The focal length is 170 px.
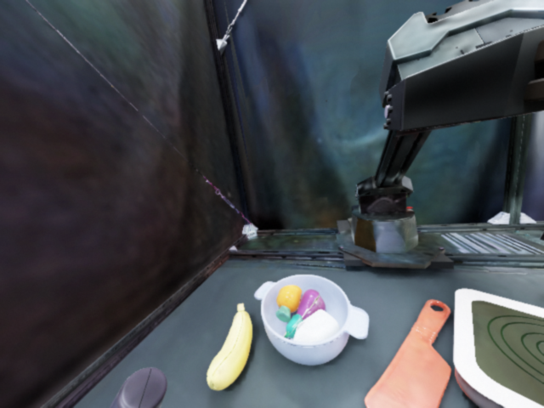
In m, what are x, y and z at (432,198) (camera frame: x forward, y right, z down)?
(0.509, 0.488, -0.017)

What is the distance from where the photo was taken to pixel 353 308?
21.0 cm

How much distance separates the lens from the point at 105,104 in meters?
0.275

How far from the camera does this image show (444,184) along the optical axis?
0.484 m

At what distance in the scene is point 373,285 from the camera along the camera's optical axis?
0.317 m

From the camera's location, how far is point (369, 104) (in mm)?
534

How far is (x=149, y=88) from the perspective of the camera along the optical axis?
1.138 feet

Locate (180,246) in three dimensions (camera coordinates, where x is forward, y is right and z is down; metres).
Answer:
(0.386, -0.211, 0.099)

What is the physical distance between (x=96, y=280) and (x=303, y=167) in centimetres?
55.1

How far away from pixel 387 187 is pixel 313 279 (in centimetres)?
22.9

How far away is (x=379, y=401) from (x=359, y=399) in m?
0.019

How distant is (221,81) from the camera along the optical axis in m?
0.565

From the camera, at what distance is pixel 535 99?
62 mm

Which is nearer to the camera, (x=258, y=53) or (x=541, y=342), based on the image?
(x=541, y=342)

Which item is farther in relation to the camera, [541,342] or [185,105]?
[185,105]

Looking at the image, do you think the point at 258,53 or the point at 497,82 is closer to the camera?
the point at 497,82

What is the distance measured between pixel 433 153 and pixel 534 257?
0.948ft
